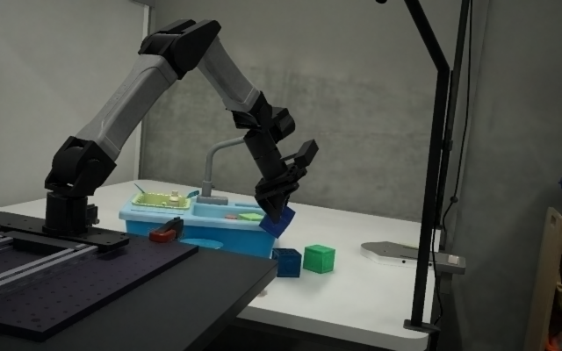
Q1. In terms of distance from the camera, by what margin does the surface at (349, 153) exceed the grey toy faucet near (203, 199)?
(A) 0.2 m
(B) 0.3 m
(C) 1.4 m
(D) 0.7 m
A1. (D)

Q2. Which one's nearer, the surface at (262, 254) or the surface at (176, 46)?
(A) the surface at (262, 254)
(B) the surface at (176, 46)
A2. (B)

Q3. Depth to the green block near (314, 255), please.
(A) 3.1 m
(B) 1.5 m
(C) 6.6 m
A3. (B)

Q4. How much further from the lens than the dark blue block near (290, 261) is the grey mounting plate near (395, 252)?
(A) 0.3 m
(B) 0.5 m
A4. (A)

Q5. How far away does the yellow plate rack near (148, 201) sit from the point where this was shot?
(A) 0.4 m
(B) 1.7 m
(C) 1.0 m
(D) 0.6 m
A5. (B)

Q6. Along the viewing direction, how far away is the surface at (399, 123)?
(A) 2.3 m
(B) 1.1 m
(C) 10.6 m
(D) 4.9 m
A6. (A)

Q7. how far away is the surface at (155, 147) from the camera in this shot
(A) 0.7 m
(B) 4.8 m
(C) 2.6 m
(D) 1.4 m
A7. (C)

Q8. Taking depth into account, what's the distance between the green block near (314, 255) and the surface at (485, 79)?
(A) 0.7 m
(B) 1.1 m
A8. (B)

